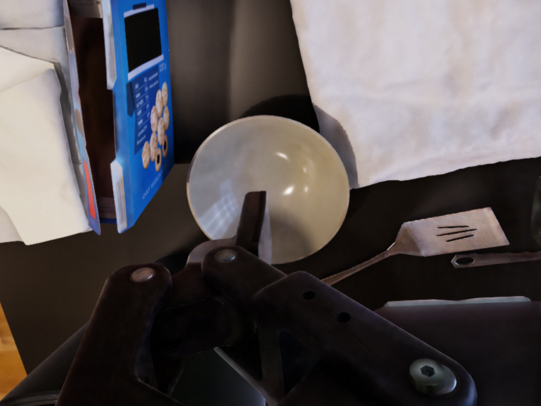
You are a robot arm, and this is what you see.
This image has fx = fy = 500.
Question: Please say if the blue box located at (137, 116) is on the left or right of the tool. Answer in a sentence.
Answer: To reach the blue box located at (137, 116), the hand has to go left.

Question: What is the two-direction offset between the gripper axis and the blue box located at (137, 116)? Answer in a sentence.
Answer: To line the gripper up with the blue box located at (137, 116) in its own frame, it should move 167 millimeters left and 44 millimeters down.

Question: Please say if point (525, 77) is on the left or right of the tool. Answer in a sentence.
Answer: To reach point (525, 77), the hand has to go right.

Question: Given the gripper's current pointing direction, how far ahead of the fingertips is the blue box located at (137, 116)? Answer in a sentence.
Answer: The axial distance from the jaws to the blue box located at (137, 116) is 250 millimeters.

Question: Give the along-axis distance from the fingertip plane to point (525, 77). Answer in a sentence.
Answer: Projected onto the approach axis, the distance from the fingertips to point (525, 77) comes to 332 millimeters.

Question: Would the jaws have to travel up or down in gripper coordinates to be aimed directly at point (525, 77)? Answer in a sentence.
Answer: In the gripper frame, pointing straight at point (525, 77) requires the gripper to move down.

